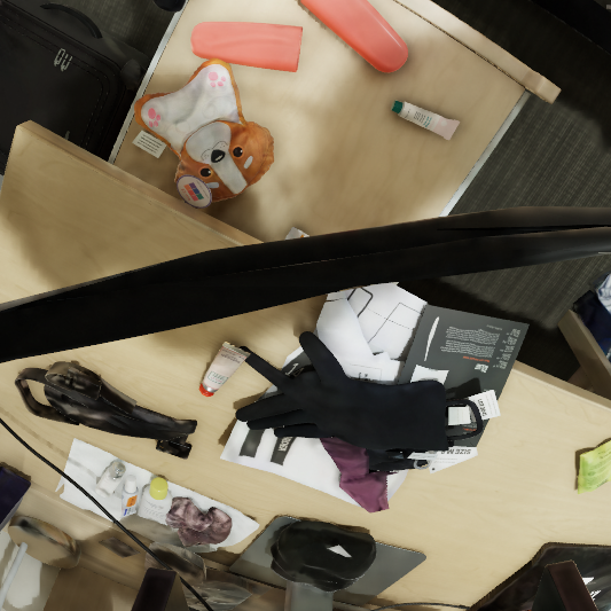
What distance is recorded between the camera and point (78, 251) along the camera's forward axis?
1.669 feet

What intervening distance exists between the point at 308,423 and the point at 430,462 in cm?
14.4

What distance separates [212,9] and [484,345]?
0.43m

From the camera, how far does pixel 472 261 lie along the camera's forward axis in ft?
0.17

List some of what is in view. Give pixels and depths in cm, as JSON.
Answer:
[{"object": "purple scrunchie", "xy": [194, 526], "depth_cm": 69.7}, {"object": "black glove", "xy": [324, 391], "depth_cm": 53.4}]

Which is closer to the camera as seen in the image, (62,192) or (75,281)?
(62,192)

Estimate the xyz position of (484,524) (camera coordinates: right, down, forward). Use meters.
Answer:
(0.252, 0.333, 0.708)

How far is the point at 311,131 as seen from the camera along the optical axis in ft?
1.64

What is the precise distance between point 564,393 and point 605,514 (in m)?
0.32

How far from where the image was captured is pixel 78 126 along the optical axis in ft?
3.23

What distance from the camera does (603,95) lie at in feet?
3.47

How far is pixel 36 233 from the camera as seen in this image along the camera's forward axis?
50.2 cm

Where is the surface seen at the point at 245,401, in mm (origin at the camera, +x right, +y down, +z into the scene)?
(-68, 111, 595)

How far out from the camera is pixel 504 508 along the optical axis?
2.251ft

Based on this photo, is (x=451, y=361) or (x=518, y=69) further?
(x=451, y=361)

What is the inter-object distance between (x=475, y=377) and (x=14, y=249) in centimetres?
51.2

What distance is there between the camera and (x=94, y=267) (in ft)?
1.70

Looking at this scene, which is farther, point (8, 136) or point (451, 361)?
point (8, 136)
